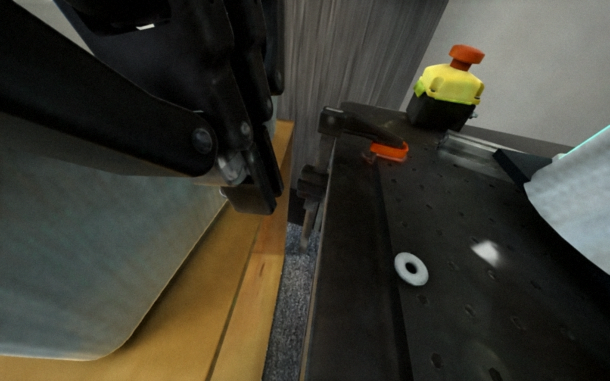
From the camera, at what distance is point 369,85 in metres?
0.50

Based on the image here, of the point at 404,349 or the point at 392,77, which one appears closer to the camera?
the point at 404,349

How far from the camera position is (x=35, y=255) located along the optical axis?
73 millimetres

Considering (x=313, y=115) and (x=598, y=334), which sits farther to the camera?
(x=313, y=115)

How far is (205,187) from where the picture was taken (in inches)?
7.03

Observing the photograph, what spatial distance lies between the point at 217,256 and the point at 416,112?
13.41 inches

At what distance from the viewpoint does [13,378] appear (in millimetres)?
121

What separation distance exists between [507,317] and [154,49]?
18.4 cm

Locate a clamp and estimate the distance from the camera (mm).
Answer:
(329, 130), 205 mm

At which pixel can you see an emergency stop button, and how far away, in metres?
(450, 102), 0.272 metres

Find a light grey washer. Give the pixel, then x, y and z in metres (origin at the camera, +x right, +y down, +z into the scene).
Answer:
(415, 278), at (0.063, 0.050, 0.108)

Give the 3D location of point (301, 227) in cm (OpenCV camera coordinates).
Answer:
(-1.8, 20.1, 102.5)

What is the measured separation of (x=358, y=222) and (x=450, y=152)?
0.15m

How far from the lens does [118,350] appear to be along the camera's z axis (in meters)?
0.14

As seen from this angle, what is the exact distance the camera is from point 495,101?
2.035 ft

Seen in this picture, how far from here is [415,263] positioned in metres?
0.12

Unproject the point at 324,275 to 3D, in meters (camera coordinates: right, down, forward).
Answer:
(0.012, 0.053, 0.118)

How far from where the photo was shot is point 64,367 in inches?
5.01

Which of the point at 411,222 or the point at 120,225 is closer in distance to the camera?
the point at 120,225

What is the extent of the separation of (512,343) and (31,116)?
17.2cm
